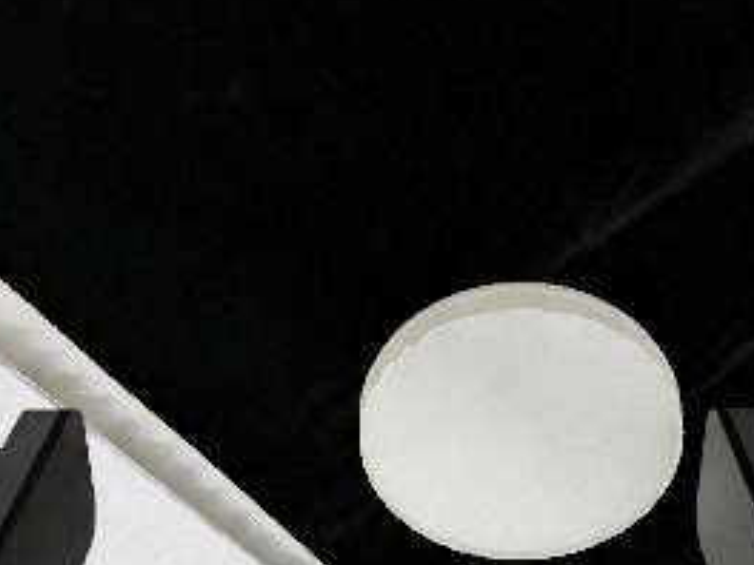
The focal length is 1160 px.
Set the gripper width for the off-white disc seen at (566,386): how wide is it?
7.7 cm
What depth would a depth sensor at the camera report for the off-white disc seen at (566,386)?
27.1 cm
